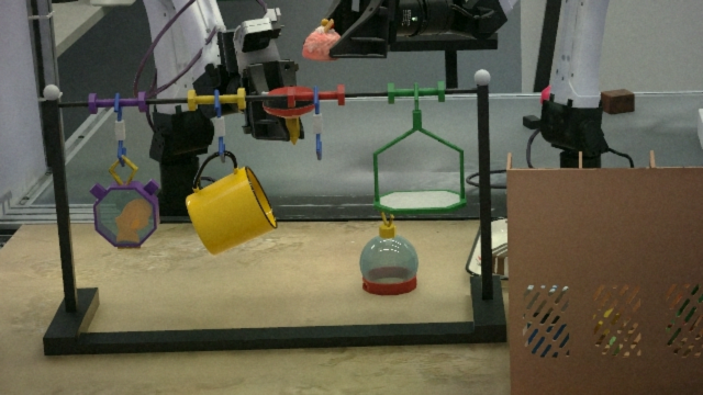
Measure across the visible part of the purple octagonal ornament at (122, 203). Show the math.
Real size ≈ 9.5 cm
Edge pixels: (96, 182), (154, 230)
Apparent size = √((154 − 96)² + (230 − 182)²) = 75 px
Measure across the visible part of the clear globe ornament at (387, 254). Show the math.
Real size ≈ 7.4 cm
Edge pixels: (361, 254), (417, 254)
Apparent size = 417 − 361 = 56 px
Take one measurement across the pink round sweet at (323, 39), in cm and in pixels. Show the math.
Real size ≈ 4.0 cm
Edge pixels: (306, 39), (337, 40)
Apparent size = √((337 − 306)² + (40 − 39)²) = 31 px
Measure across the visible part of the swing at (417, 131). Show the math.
Real size ≈ 16.3 cm
Edge pixels: (416, 82), (420, 213)
Apparent size = √((420 − 416)² + (213 − 82)²) = 131 px
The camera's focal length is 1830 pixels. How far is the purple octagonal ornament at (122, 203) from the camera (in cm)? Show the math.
Distance from the camera = focal length × real size ÷ apparent size = 1830 × 9.5 ÷ 75 = 231.8 cm
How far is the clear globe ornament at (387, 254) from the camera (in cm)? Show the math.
Distance from the camera = focal length × real size ÷ apparent size = 1830 × 7.4 ÷ 56 = 241.8 cm
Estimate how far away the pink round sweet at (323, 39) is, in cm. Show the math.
Distance from the camera = focal length × real size ÷ apparent size = 1830 × 4.0 ÷ 31 = 236.1 cm
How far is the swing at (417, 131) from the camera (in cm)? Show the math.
Distance from the camera = focal length × real size ÷ apparent size = 1830 × 16.3 ÷ 131 = 227.7 cm
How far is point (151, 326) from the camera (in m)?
2.374
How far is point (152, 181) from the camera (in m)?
2.313
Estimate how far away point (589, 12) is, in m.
2.660
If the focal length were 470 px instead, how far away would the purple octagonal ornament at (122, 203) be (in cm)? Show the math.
Distance from the camera = focal length × real size ÷ apparent size = 470 × 9.5 ÷ 75 = 59.5 cm
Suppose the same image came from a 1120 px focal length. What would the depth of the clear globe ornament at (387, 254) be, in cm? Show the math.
Distance from the camera = focal length × real size ÷ apparent size = 1120 × 7.4 ÷ 56 = 148.0 cm
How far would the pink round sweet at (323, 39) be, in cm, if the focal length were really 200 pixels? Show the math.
Distance from the camera = focal length × real size ÷ apparent size = 200 × 4.0 ÷ 31 = 25.8 cm
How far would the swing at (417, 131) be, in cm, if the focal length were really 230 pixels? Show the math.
Distance from the camera = focal length × real size ÷ apparent size = 230 × 16.3 ÷ 131 = 28.6 cm
